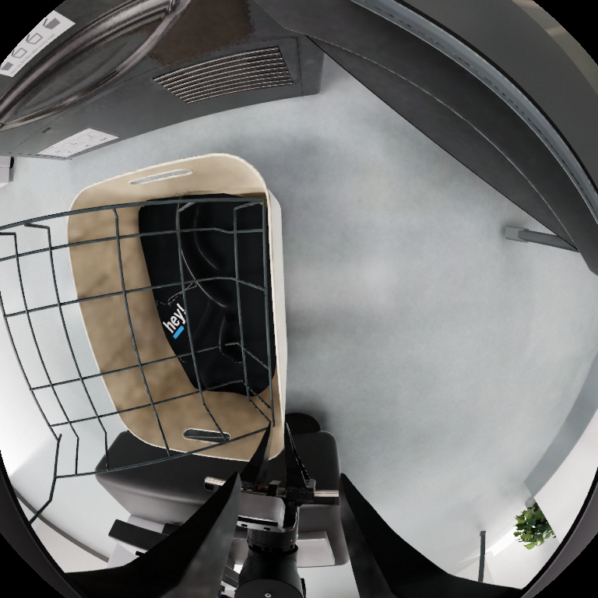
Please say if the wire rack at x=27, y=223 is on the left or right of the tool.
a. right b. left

b

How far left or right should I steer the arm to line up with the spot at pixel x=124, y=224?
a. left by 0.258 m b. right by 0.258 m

a

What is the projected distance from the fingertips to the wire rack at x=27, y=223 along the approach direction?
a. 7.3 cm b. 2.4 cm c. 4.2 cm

a

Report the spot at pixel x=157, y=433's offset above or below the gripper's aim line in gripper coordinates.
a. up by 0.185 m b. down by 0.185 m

b

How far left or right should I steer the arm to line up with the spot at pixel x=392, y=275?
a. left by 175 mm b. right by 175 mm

b

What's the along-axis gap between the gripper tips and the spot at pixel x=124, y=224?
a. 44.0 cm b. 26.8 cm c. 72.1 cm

b

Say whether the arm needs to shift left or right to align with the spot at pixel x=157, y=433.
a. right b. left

b

